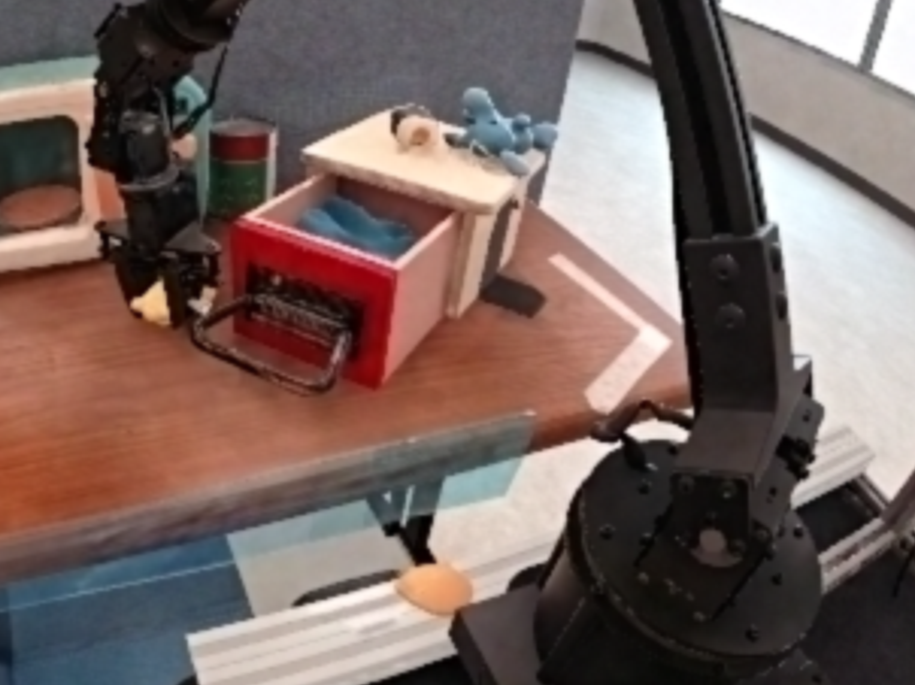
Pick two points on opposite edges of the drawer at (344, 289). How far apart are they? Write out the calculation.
Physical size ~ 14.9 cm
Endpoints: (230, 243), (432, 324)
Apparent size = sqrt((432 - 230)**2 + (324 - 243)**2) = 218 px
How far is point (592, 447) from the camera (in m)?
1.410
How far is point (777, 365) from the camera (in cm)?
17.4
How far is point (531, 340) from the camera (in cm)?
49.8
